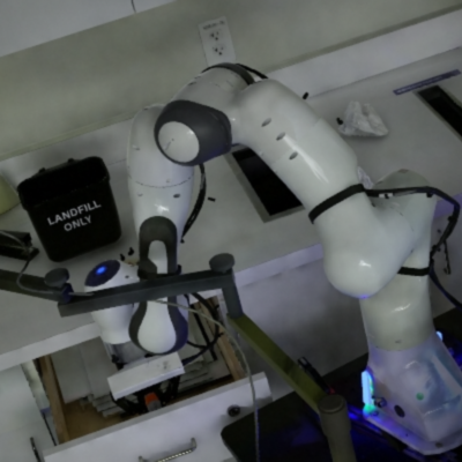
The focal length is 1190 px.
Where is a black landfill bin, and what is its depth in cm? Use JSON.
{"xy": [59, 210], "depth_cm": 245.1}
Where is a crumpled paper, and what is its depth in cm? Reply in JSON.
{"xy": [359, 126], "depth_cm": 265.5}
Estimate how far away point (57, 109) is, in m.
2.780
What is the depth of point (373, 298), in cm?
186.7
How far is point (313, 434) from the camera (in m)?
2.051
